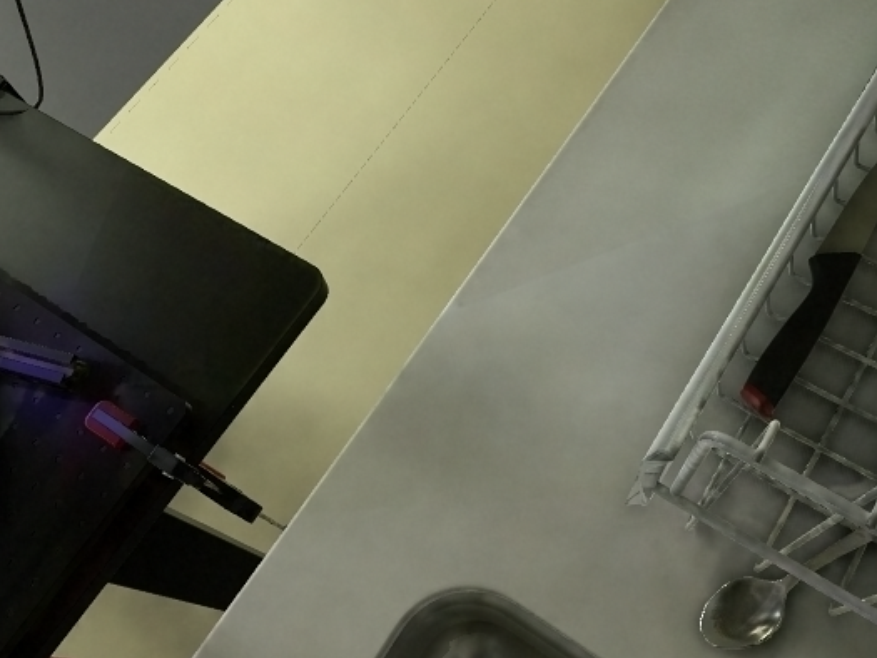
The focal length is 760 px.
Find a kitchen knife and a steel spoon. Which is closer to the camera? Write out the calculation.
Kitchen knife: at (851, 236), depth ≈ 51.0 cm
Steel spoon: at (749, 598), depth ≈ 44.6 cm
Comparison: 44.6 < 51.0
Closer: steel spoon
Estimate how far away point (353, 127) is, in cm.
172.4
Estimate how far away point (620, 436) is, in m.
0.496
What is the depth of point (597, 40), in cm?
172.7
